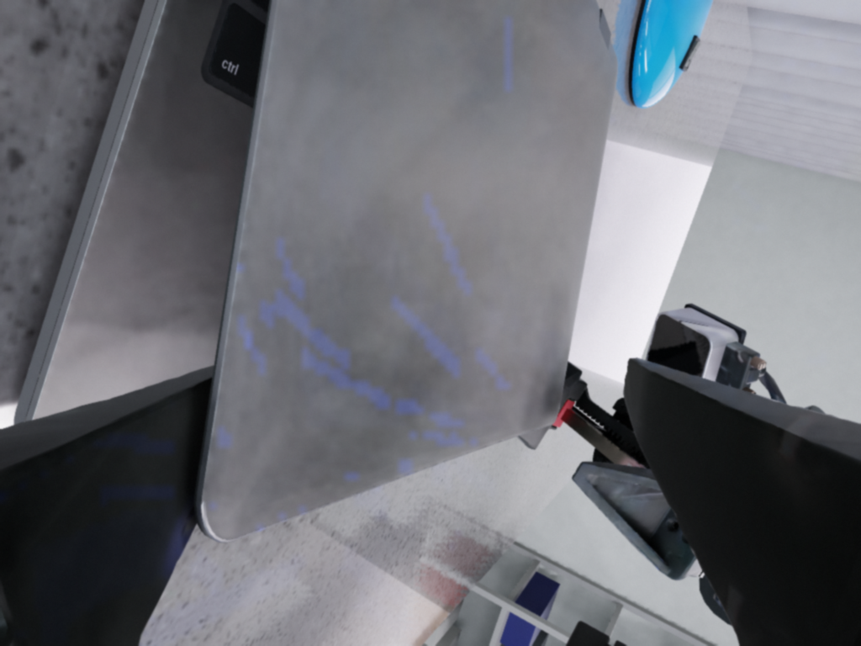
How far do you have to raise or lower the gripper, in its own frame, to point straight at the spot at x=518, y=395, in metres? In the end effector's frame, the vertical correction needed to align with the spot at x=518, y=395 is 0.093 m down.
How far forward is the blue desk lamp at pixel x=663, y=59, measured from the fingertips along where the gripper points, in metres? Estimated 0.372 m.
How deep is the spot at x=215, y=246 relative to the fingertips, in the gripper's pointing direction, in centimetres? The spot at x=215, y=246: 2.7 cm.
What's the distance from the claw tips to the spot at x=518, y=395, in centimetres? roughly 16.3 cm
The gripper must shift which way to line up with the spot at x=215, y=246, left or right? Left, no doubt.
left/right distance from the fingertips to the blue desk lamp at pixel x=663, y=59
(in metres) Roughly 0.159 m right for the blue desk lamp at pixel x=663, y=59.
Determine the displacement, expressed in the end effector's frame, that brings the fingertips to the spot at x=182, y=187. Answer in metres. The TCP reaches the spot at x=182, y=187 after a tool-frame translation of 0.057 m left, 0.036 m up and 0.019 m forward.
